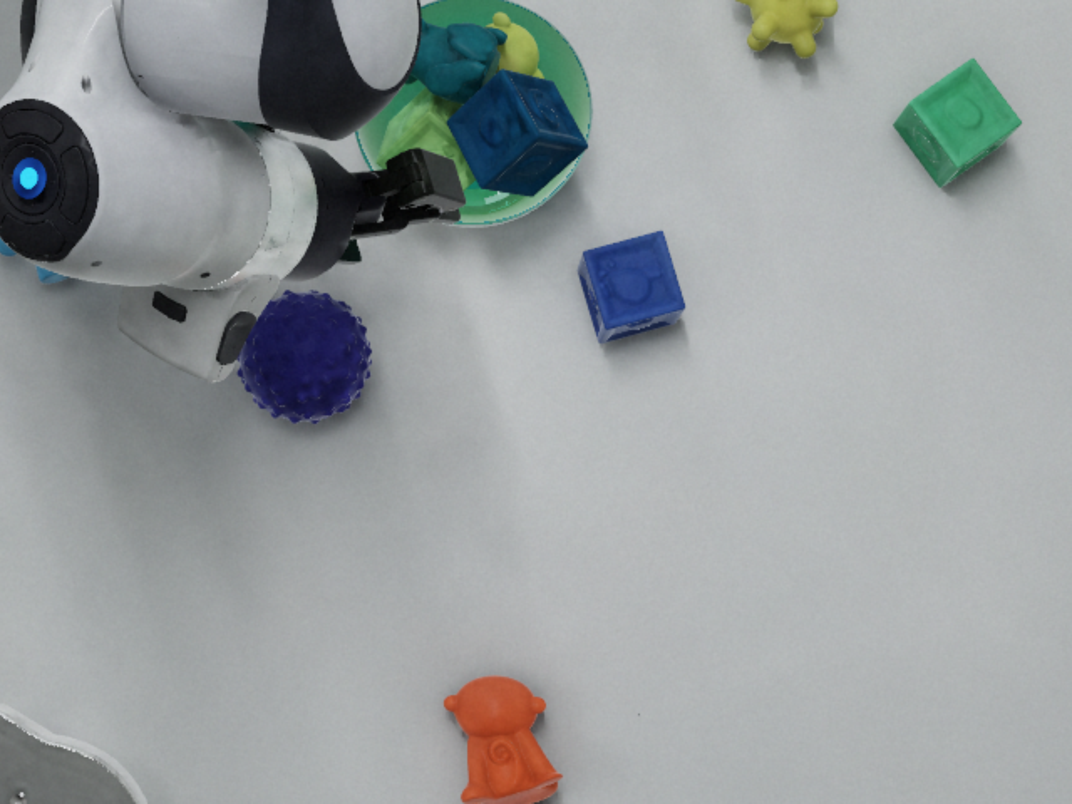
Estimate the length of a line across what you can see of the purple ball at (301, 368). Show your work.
Physical size ≈ 8.5 cm
Endpoints: (275, 418), (339, 299)
Size in the image = √((339 - 275)² + (418 - 299)²) = 135 px
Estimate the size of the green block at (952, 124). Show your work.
Physical size ≈ 7.2 cm
Endpoints: (914, 154), (997, 91)
Size in the image = √((997 - 914)² + (154 - 91)²) = 104 px
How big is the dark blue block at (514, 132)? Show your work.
Physical size ≈ 7.4 cm
Endpoints: (477, 90), (554, 177)
Size in the image = √((554 - 477)² + (177 - 90)²) = 116 px
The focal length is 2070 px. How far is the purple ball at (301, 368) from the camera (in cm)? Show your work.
Distance = focal length × physical size / size in the image = 2070 × 8.5 / 135 = 130.3 cm
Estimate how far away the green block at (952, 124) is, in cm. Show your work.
Distance = focal length × physical size / size in the image = 2070 × 7.2 / 104 = 143.3 cm
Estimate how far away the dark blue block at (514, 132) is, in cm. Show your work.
Distance = focal length × physical size / size in the image = 2070 × 7.4 / 116 = 132.1 cm
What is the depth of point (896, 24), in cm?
141.4
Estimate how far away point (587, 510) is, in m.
1.356
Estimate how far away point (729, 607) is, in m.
1.351
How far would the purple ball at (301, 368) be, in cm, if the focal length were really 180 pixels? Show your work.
Distance = focal length × physical size / size in the image = 180 × 8.5 / 135 = 11.3 cm
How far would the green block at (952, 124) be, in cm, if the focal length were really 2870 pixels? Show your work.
Distance = focal length × physical size / size in the image = 2870 × 7.2 / 104 = 198.7 cm
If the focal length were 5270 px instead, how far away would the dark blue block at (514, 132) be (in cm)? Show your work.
Distance = focal length × physical size / size in the image = 5270 × 7.4 / 116 = 336.2 cm
